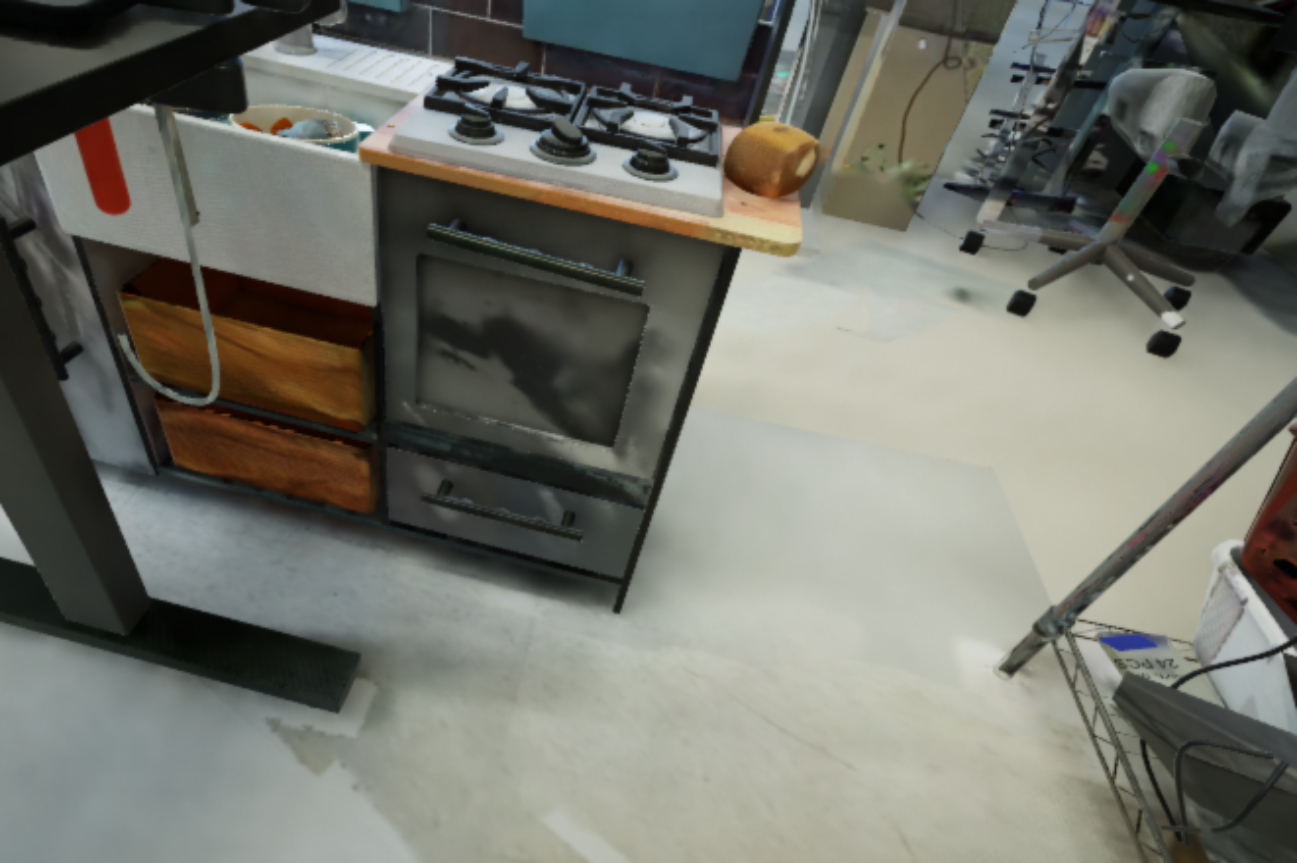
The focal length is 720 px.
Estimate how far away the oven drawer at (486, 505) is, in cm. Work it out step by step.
Real size ≈ 32.6 cm
Edges: (386, 480), (633, 542)
Size in pixels = sqrt((633 - 386)^2 + (542 - 480)^2) = 255 px
Depth = focal length * real size / size in pixels = 720 * 32.6 / 255 = 92.0 cm
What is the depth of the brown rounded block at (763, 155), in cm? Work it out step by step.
Real size ≈ 7.9 cm
Edges: (731, 139), (809, 178)
Size in pixels = sqrt((809 - 731)^2 + (178 - 139)^2) = 87 px
Depth = focal length * real size / size in pixels = 720 * 7.9 / 87 = 65.4 cm
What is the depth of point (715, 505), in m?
1.204
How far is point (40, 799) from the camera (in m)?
0.748
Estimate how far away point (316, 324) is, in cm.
103.3
